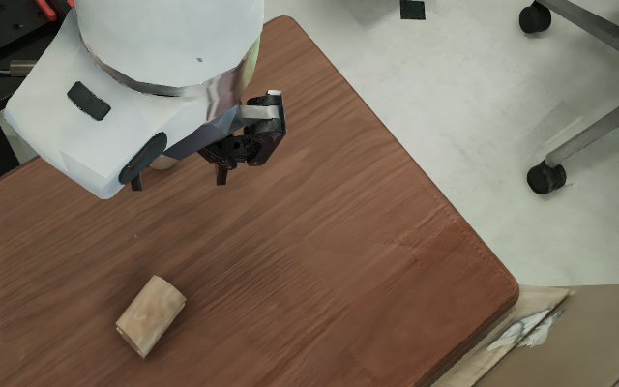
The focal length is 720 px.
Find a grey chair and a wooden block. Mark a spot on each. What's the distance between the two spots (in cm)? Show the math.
Grey chair: pixel (537, 176), depth ≈ 149.3 cm
Wooden block: pixel (165, 298), depth ≈ 54.4 cm
Difference in the image plane ≈ 59.2 cm
Depth difference = 149.3 - 54.4 = 94.9 cm
Straight-line distance = √(difference in the image plane² + depth difference²) = √(59.2² + 94.9²) = 111.9 cm
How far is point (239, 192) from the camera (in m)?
0.618
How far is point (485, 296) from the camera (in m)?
0.623
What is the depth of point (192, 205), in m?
0.606
